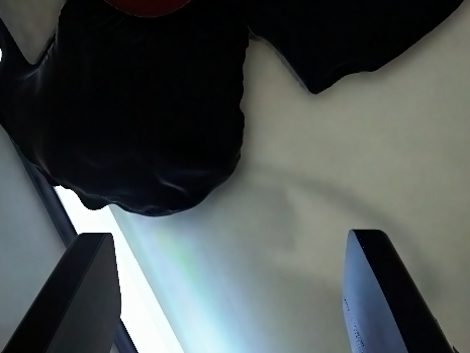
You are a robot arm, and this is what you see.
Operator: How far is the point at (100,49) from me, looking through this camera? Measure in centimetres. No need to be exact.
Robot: 24 cm.
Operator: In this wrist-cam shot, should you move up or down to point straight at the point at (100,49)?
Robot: Up.
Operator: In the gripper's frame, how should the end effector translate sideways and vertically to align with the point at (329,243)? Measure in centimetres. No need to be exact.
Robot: Right 6 cm, down 10 cm.
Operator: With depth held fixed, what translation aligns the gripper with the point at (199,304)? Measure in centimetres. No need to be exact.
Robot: Left 3 cm, down 21 cm.
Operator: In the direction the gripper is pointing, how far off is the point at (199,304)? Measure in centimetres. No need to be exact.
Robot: 21 cm.
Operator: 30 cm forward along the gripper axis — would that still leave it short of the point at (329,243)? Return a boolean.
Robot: False
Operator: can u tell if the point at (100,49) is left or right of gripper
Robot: Left.
